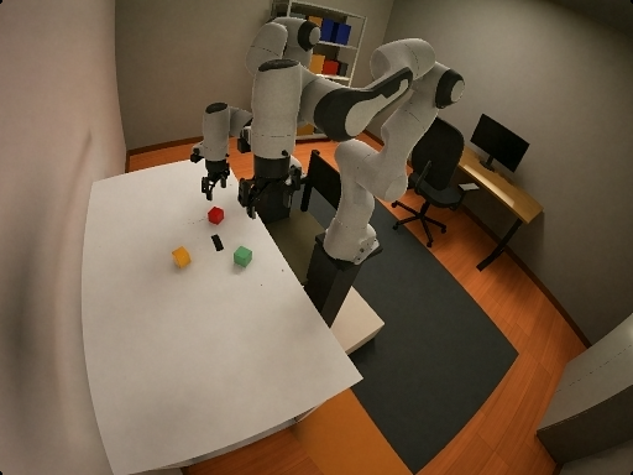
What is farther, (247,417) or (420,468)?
(420,468)

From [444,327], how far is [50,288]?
218.6 centimetres

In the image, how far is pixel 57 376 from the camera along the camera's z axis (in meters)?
0.355

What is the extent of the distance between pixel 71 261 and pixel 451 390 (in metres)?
2.095

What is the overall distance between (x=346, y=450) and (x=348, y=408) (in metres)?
0.247

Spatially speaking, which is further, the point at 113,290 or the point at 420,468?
the point at 420,468

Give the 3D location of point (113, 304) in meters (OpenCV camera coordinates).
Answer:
(-0.658, 0.218, 0.686)

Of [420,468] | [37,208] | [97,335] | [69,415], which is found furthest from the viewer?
[420,468]

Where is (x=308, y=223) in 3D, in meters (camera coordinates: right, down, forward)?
(-0.041, -0.073, 1.392)

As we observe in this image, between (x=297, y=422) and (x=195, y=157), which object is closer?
(x=195, y=157)

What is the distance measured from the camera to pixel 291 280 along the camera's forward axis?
915 mm

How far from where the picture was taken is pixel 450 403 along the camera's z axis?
4.442 ft

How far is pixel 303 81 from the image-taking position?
0.429 metres

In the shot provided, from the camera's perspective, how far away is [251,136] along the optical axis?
47.5cm

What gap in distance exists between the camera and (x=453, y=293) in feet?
6.683

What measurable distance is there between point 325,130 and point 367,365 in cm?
146.2

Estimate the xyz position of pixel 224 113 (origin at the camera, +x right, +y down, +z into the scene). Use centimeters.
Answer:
(-27.5, -37.1, 72.0)

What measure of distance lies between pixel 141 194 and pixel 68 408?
97.3cm

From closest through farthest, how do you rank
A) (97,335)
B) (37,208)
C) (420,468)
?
(37,208)
(97,335)
(420,468)

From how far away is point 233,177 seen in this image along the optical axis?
1.282 m

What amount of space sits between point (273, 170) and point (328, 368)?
0.556 metres

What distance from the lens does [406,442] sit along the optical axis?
3.819 ft

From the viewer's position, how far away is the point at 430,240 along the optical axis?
92.18 inches
